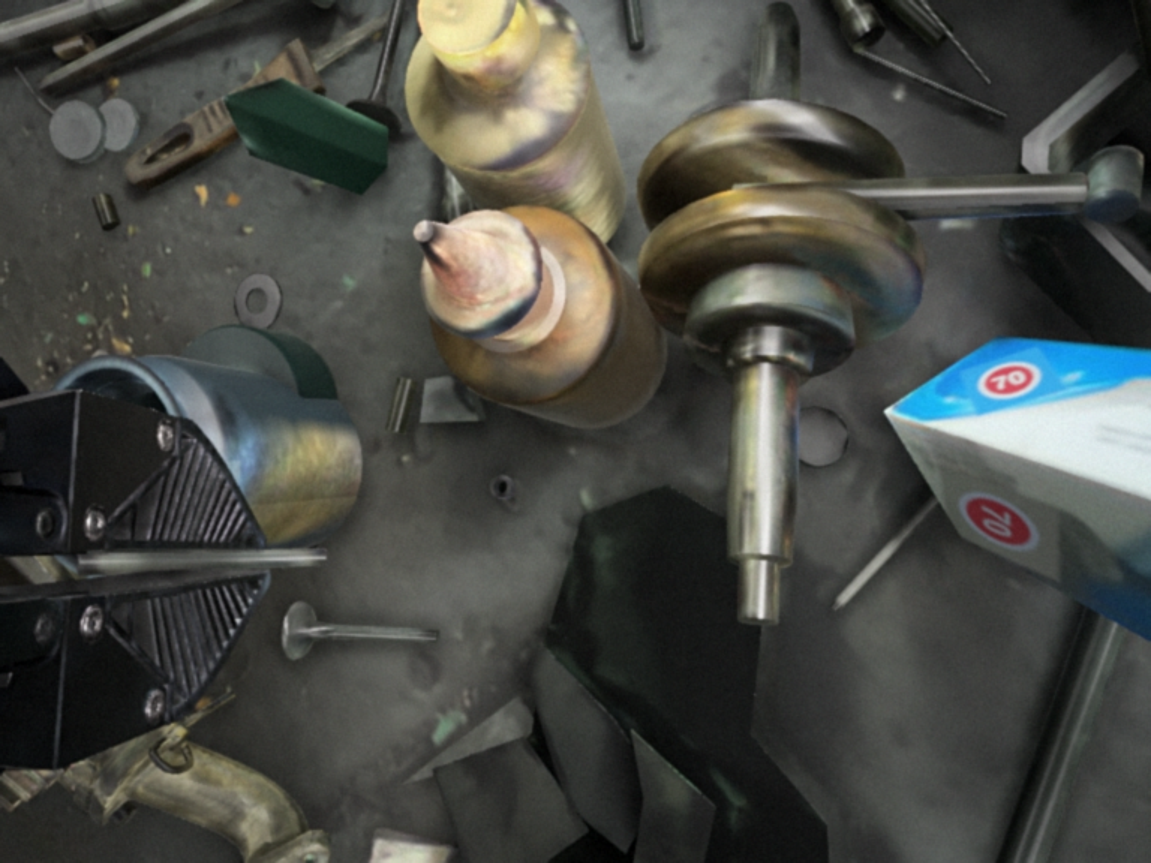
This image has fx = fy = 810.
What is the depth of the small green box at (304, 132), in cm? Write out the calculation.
True size ≈ 3.0 cm
Edge pixels: (289, 169), (320, 96)
Size in the image = √((320 − 289)² + (169 − 96)²) = 79 px
Distance from the camera = focal length × true size ÷ size in the image = 810 × 3.0 ÷ 79 = 30.8 cm
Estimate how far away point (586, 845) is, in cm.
28.6
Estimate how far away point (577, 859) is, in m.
0.286
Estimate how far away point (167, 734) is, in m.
0.292
